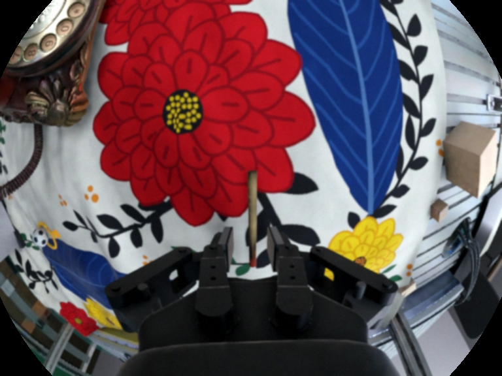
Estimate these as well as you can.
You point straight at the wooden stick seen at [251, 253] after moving 2 mm right and 26 mm down.
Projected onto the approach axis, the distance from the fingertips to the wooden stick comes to 26 mm.
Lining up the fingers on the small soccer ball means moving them 369 mm left and 53 mm down.
